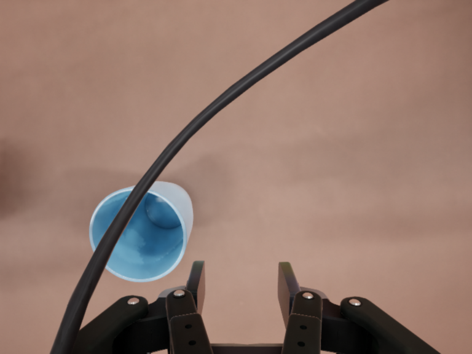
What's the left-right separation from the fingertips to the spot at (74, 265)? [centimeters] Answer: left 19.0
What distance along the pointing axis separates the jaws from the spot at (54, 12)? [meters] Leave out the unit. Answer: 0.174
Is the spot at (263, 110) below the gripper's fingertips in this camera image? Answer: no
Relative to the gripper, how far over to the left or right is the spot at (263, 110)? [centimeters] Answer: right 2.8
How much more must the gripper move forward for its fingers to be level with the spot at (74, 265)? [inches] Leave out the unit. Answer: 6.9
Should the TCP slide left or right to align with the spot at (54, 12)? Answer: left
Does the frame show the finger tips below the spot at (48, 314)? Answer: no
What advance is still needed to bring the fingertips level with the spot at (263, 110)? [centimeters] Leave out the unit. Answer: 17.0
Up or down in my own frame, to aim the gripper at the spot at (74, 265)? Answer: down
